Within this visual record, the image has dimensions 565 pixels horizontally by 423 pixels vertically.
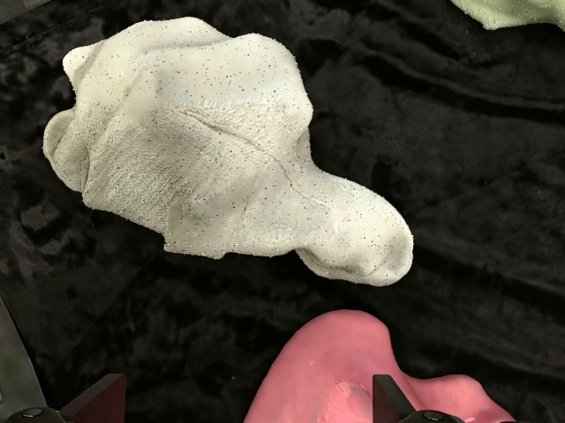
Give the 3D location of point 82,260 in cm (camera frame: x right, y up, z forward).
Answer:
(-13.5, -3.3, 29.5)

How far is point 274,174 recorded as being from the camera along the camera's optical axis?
0.249 metres

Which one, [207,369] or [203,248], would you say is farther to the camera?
[207,369]

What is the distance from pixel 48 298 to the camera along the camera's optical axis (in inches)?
11.77

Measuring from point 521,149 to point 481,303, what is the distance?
0.108 meters

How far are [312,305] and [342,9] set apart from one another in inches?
7.95

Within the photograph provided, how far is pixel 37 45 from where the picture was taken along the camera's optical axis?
0.971 ft

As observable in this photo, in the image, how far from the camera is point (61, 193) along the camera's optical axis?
297 mm

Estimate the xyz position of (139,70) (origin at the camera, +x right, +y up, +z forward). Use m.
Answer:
(-0.070, 0.069, 0.214)

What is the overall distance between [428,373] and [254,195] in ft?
0.558

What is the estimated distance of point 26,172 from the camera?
300mm

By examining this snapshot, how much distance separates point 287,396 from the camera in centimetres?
26.4

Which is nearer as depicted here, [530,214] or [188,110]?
[188,110]

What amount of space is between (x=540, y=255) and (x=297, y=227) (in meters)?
0.171

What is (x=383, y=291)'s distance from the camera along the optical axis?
299mm

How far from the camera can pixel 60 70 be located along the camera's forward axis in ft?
0.982

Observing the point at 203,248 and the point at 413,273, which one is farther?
the point at 413,273
